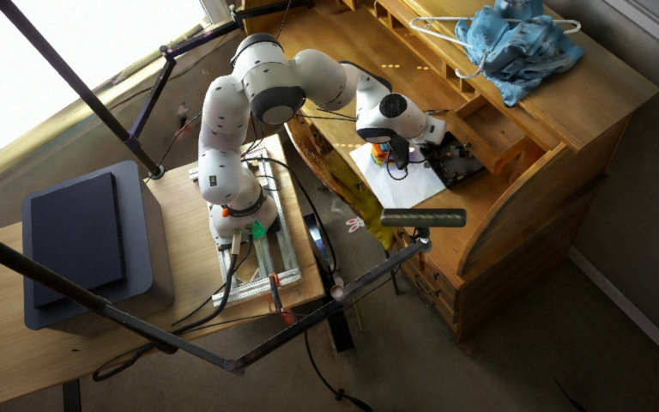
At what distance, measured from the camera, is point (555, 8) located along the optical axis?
5.032 ft

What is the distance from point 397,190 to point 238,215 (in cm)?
49.8

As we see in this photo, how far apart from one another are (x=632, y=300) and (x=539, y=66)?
122.9 cm

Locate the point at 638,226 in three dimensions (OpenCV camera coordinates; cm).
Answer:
(97.2, 6.3, 182.6)

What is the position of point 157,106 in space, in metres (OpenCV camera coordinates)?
(-0.688, -0.400, 2.323)

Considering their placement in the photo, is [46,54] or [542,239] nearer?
[46,54]

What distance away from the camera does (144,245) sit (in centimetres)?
165.1

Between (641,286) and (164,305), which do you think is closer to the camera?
(164,305)

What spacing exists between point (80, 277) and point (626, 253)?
175.2 centimetres

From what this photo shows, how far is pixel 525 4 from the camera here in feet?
4.677

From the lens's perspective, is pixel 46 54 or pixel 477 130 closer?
pixel 46 54

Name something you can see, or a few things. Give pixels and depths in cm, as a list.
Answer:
- dark rectangular box (73, 248): 164.8 cm
- wooden furniture (311, 156): 204.1 cm
- blue cloth (511, 61): 138.3 cm

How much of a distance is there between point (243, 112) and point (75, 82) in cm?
56.0

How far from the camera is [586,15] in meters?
1.449

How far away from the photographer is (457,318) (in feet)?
6.671

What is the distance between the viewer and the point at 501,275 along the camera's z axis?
1.880 metres

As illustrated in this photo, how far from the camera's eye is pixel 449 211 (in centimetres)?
118.6

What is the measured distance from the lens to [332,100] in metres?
1.351
